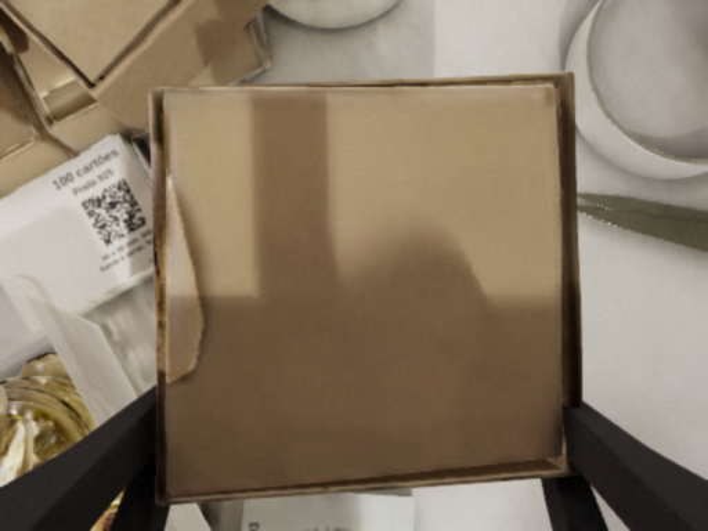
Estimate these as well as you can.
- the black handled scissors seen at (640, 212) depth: 22.8 centimetres
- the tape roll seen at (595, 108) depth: 21.3 centimetres
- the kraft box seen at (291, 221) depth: 11.0 centimetres
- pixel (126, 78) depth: 17.5 centimetres
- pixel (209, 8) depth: 18.1 centimetres
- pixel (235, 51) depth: 21.8 centimetres
